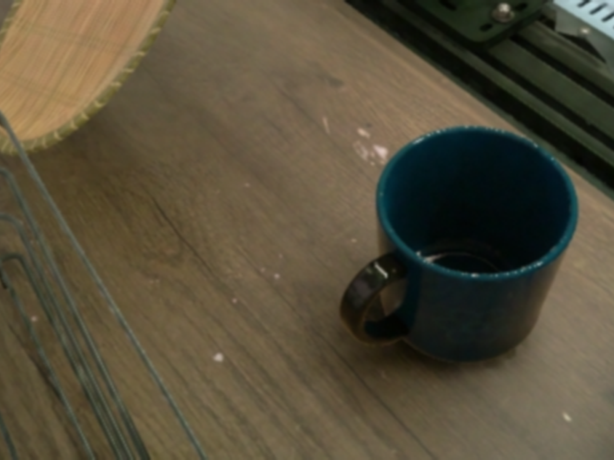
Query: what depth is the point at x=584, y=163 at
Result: 0.524 meters
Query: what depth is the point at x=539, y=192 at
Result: 0.402 meters
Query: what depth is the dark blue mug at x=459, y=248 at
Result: 0.455 meters
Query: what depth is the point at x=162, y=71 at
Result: 0.566 meters
